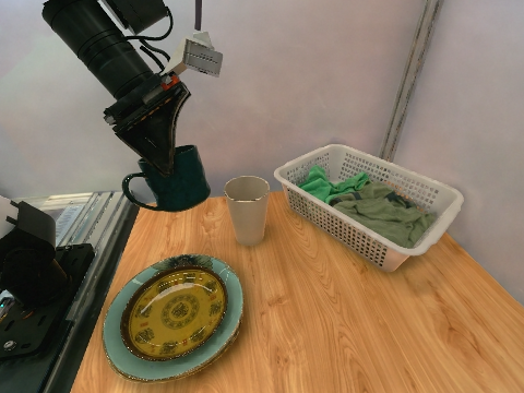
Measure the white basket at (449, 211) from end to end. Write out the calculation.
Physical size ≈ 35.8 cm
Opposite edges: (304, 153), (437, 242)
Size in the image = √((437 − 304)² + (242 − 153)²) = 160 px
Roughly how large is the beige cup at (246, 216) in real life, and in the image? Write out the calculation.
Physical size ≈ 14.4 cm
Opposite edges: (246, 176), (246, 245)
Size in the image = 245 − 176 = 69 px
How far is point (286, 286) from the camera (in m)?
0.46
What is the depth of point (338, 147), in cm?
71.1
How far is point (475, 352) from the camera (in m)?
0.38
